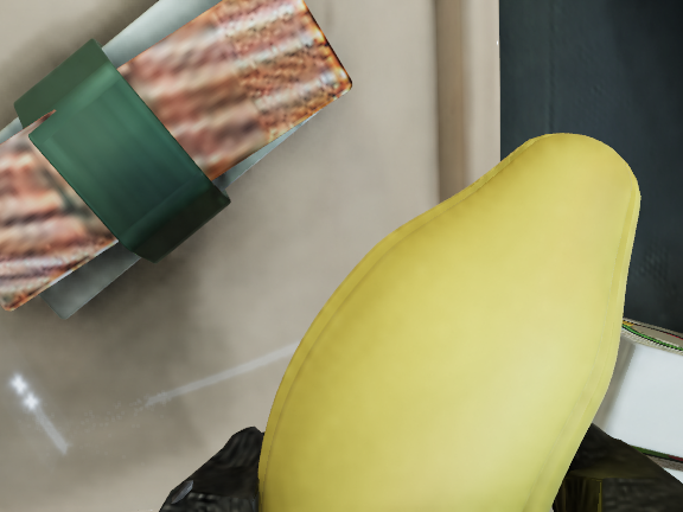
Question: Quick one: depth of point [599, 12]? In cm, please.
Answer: 20.2 cm

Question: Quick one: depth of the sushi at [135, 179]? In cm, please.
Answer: 15.3 cm

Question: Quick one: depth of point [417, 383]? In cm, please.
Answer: 9.0 cm

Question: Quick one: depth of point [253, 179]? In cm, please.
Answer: 19.2 cm

